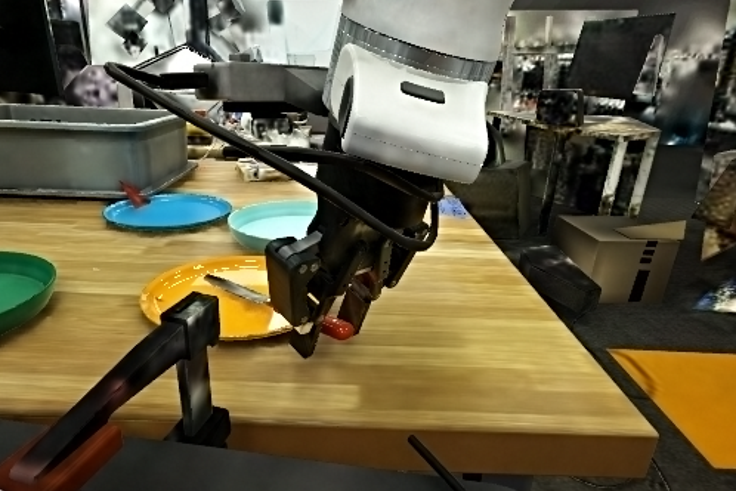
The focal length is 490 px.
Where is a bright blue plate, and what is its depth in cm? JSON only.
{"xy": [179, 207], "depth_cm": 74.3}
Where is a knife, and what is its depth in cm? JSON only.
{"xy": [228, 284], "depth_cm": 47.5}
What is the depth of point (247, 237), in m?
0.576
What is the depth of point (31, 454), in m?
0.148
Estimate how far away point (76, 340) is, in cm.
38.6
